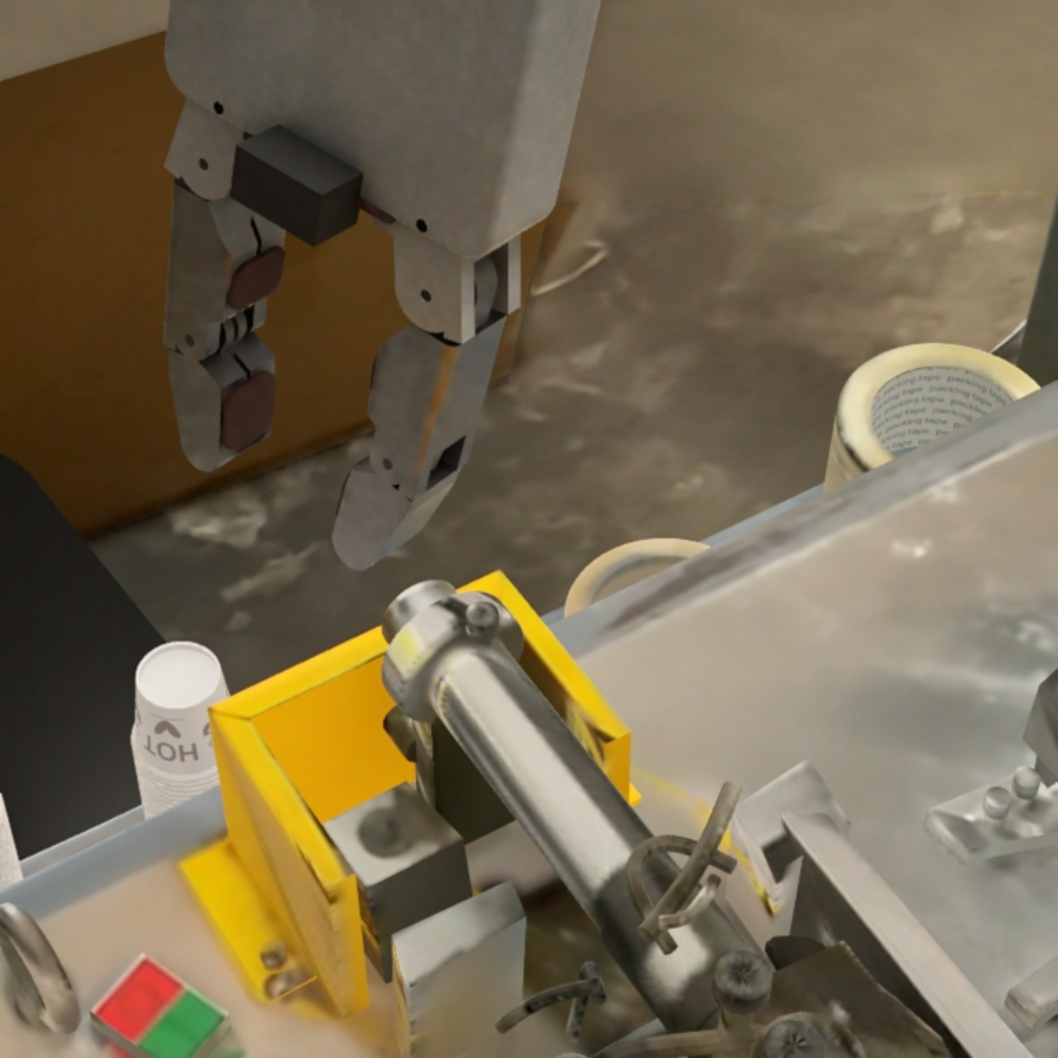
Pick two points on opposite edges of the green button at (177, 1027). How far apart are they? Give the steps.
Physical span ≈ 1.7 cm
Endpoints: (161, 1015), (199, 1044)
Apparent span = sqrt((199 - 161)^2 + (1044 - 1015)^2) = 48 px
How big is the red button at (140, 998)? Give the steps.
Physical span ≈ 2.3 cm
Endpoints: (119, 1027), (159, 974)
Apparent span = sqrt((159 - 119)^2 + (1027 - 974)^2) = 66 px
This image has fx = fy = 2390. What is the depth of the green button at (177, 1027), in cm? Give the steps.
Distance = focal length * physical span / apparent span = 2390 * 1.7 / 48 = 84.6 cm
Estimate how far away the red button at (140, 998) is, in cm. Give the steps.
Distance = focal length * physical span / apparent span = 2390 * 2.3 / 66 = 83.3 cm
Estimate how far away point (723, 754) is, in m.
0.906
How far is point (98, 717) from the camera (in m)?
1.653
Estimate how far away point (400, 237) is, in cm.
85.4
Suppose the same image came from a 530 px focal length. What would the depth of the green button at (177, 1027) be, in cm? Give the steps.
Distance = focal length * physical span / apparent span = 530 * 1.7 / 48 = 18.8 cm
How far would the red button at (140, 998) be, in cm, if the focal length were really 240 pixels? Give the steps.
Distance = focal length * physical span / apparent span = 240 * 2.3 / 66 = 8.4 cm
